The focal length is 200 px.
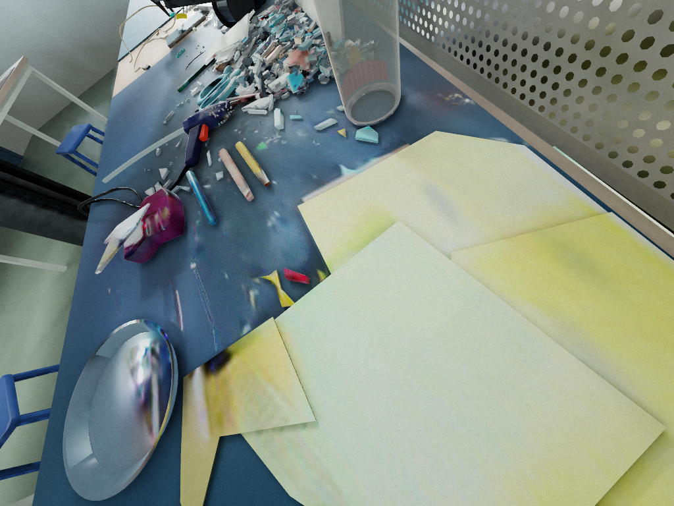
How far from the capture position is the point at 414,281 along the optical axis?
179mm

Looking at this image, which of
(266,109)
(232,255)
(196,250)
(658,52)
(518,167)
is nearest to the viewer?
(658,52)

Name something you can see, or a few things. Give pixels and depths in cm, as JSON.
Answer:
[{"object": "translucent cup", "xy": [357, 44], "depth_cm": 18.5}, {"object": "pale yellow sheets", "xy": [490, 194], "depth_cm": 18.6}, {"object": "paper sheet", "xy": [465, 371], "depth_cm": 14.9}, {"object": "light blue scissors", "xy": [226, 87], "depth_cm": 40.0}, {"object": "shiny oval dish", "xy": [134, 391], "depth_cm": 24.2}]

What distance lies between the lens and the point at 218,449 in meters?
0.193

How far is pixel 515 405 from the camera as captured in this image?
0.446 ft

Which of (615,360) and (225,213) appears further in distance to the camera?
(225,213)

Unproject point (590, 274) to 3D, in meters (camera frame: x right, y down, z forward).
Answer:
(0.179, 0.015, 0.145)

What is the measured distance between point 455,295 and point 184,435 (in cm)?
29.2

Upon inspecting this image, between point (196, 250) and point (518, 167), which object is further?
point (196, 250)

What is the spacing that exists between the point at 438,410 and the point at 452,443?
0.063 feet

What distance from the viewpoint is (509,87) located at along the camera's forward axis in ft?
0.650

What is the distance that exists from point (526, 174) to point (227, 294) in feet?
1.088

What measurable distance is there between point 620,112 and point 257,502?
398 millimetres

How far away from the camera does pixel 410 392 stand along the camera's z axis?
157 mm

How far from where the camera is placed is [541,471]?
0.124 m

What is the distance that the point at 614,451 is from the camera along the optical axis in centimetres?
11.7

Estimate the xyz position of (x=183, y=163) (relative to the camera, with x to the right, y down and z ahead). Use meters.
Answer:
(-0.282, -0.164, 0.378)

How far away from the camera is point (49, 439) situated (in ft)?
0.863
